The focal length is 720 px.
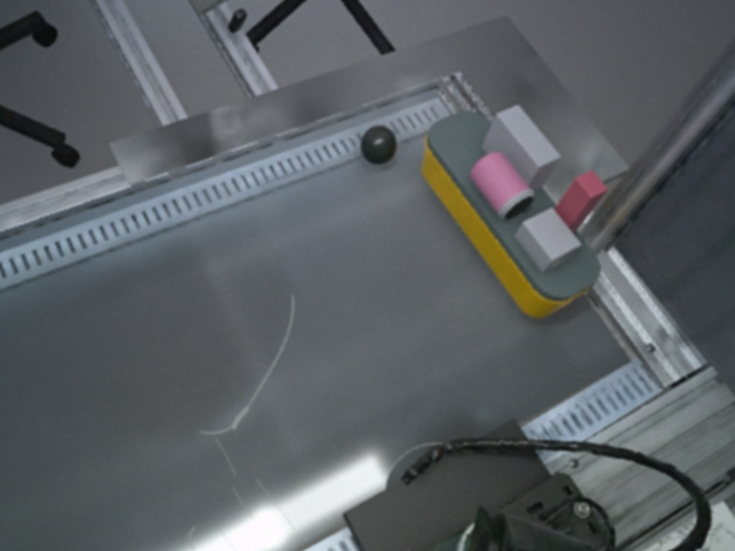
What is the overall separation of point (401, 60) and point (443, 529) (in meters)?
0.54

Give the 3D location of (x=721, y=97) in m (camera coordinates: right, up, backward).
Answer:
(0.275, 0.138, -0.570)

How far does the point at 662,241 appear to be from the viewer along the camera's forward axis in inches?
28.70

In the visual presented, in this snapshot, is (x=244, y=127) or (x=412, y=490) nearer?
(x=412, y=490)

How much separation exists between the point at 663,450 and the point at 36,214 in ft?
2.14

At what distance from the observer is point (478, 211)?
714 mm

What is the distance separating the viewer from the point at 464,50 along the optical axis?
894 mm

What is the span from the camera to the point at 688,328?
0.75 meters

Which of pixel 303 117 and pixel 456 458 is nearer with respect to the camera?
pixel 456 458

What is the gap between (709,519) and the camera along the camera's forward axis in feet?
1.59

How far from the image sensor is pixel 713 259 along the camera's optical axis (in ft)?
2.24

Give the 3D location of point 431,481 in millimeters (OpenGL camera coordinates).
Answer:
(56, -179, -624)

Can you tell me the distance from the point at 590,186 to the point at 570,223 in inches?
1.85

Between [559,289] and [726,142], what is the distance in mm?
186

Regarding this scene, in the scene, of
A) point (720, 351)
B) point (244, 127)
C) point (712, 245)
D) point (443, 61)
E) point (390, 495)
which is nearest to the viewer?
point (390, 495)

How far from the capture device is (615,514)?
2.140 ft

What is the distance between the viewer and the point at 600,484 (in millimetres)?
662
